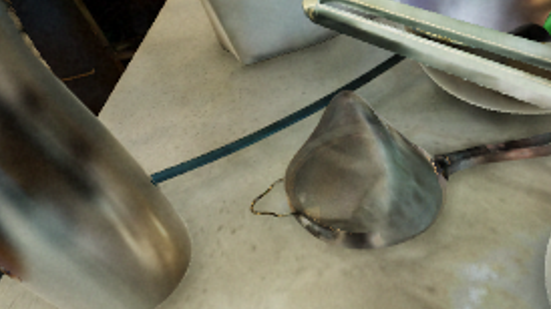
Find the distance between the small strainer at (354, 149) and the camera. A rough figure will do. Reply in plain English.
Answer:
Along the camera's viewing axis, the small strainer at (354, 149) is 19 centimeters out.
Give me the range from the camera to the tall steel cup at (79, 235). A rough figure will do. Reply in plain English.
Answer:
The range from the camera to the tall steel cup at (79, 235) is 15 centimeters.
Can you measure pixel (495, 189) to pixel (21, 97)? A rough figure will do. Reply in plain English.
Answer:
The actual distance between pixel (495, 189) and pixel (21, 97) is close to 24 centimeters.
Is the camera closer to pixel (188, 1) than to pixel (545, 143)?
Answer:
No.
